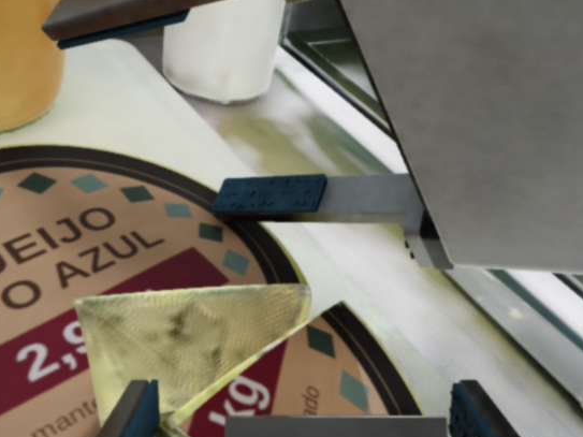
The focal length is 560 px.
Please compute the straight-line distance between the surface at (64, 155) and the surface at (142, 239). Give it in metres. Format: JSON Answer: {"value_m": 0.065}
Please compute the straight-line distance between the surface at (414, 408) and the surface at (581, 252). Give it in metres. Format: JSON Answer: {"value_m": 0.080}
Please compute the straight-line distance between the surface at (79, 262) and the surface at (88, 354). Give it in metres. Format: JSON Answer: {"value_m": 0.042}
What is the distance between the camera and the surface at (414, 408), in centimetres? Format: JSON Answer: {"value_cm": 20.5}
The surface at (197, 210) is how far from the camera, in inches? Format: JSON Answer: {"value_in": 10.2}
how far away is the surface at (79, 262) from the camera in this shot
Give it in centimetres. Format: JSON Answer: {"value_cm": 21.7}
